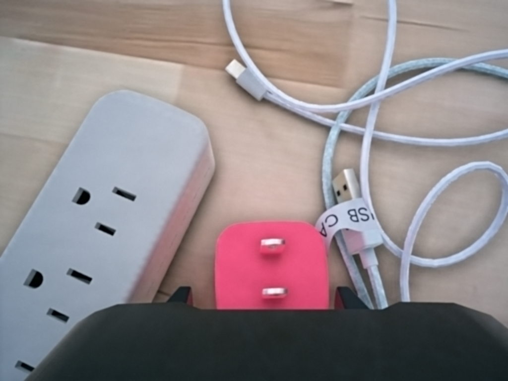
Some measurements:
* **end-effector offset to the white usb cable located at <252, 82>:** 0.2 in left, 2.3 in up, 2.7 in forward.
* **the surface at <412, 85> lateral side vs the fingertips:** Right.
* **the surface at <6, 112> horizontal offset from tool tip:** 4.3 in left.
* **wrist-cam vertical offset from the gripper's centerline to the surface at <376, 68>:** 2.5 in up.
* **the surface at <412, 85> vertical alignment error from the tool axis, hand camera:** 2.7 in up.
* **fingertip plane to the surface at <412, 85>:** 1.1 in.
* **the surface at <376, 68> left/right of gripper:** Right.
